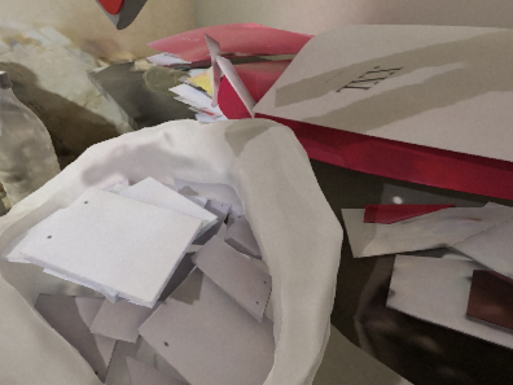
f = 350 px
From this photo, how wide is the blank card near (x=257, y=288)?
It measures about 3.1 centimetres.

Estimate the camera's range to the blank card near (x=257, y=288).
Estimated at 24.7 centimetres.

